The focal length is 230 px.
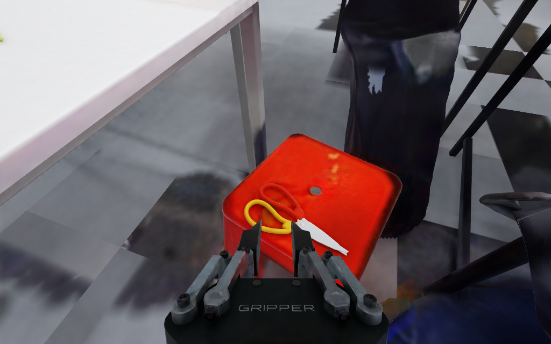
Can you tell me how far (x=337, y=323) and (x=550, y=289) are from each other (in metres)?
0.31

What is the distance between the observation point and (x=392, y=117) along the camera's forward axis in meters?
0.50

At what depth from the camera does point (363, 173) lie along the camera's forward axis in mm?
485

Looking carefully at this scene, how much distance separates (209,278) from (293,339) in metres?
0.05

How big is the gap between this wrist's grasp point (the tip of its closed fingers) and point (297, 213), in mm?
204

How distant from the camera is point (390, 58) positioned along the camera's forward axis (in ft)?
1.84

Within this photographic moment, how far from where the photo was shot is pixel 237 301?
106 mm

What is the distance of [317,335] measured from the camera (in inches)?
3.54

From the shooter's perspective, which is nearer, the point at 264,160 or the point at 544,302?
the point at 544,302

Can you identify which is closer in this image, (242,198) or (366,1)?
(242,198)

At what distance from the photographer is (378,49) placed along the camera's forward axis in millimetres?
585

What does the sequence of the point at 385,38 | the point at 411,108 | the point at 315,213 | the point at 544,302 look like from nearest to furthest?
the point at 544,302, the point at 315,213, the point at 411,108, the point at 385,38

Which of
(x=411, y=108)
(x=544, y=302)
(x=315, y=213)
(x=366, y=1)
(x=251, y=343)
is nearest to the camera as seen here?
(x=251, y=343)

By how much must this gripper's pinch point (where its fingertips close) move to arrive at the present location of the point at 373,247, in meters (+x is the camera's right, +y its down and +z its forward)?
(0.162, 0.079, 0.175)

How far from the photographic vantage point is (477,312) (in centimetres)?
60.8

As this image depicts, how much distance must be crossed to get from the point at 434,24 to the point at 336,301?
878mm

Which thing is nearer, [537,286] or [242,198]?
[537,286]

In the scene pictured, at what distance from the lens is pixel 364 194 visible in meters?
0.45

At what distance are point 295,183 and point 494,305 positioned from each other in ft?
2.19

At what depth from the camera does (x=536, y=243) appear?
274mm

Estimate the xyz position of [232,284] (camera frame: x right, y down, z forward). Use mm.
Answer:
(-21, 55, 114)

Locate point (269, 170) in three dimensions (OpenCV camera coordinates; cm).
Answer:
(-1.2, -0.4, 49.2)

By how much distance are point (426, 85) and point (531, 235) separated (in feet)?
1.48

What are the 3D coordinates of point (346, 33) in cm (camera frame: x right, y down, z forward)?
(19.1, -37.2, 62.8)

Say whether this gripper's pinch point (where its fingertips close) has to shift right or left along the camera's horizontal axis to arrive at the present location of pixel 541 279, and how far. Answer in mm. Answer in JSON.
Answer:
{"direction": "right", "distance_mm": 294}

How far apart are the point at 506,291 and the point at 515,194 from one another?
0.28 metres

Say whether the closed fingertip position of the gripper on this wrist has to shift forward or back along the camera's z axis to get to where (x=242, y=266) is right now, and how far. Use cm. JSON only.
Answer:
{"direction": "back", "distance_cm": 8.3}
